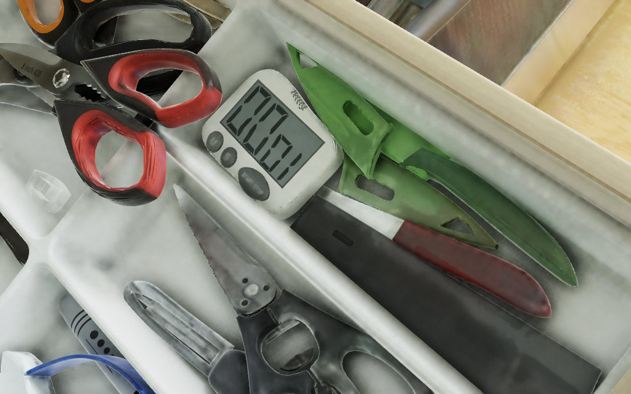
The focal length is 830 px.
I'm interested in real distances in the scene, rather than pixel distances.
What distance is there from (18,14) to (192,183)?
22.6 centimetres

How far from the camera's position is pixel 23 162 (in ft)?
1.823

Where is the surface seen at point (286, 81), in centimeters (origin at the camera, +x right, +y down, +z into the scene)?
(-1.7, -6.6, 47.3)

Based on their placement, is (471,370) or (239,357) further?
(239,357)

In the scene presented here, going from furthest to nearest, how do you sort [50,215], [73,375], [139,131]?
1. [50,215]
2. [73,375]
3. [139,131]

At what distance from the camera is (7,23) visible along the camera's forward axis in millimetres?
609

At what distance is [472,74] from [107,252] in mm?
254

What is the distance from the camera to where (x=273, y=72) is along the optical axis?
0.478 metres

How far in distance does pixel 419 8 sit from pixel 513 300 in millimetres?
493

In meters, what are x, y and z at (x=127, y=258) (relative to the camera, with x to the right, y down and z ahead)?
(-0.112, 0.037, 0.493)

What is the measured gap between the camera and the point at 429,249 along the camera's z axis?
0.407 metres

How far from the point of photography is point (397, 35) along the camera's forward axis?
367mm

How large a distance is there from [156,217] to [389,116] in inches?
6.11

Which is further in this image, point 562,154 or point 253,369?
point 253,369

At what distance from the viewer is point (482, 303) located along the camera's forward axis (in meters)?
0.390

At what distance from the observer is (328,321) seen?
0.415 meters

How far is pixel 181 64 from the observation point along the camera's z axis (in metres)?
0.452
